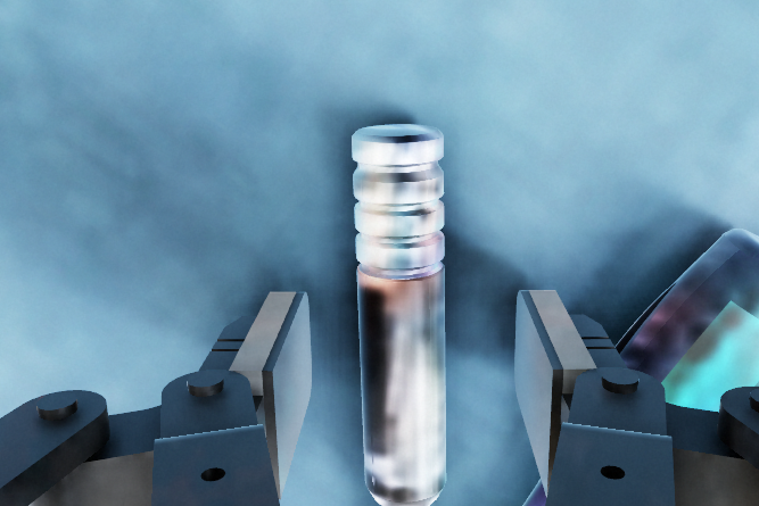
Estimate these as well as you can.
**What direction, left or right, puts the gripper in line with the surface at (336, 504)?**
left

**Are my finger tips less than 8.8cm off from the surface at (198, 200)?**
yes

**Quick one: depth of the surface at (336, 504)? A rough figure will do.**
18cm

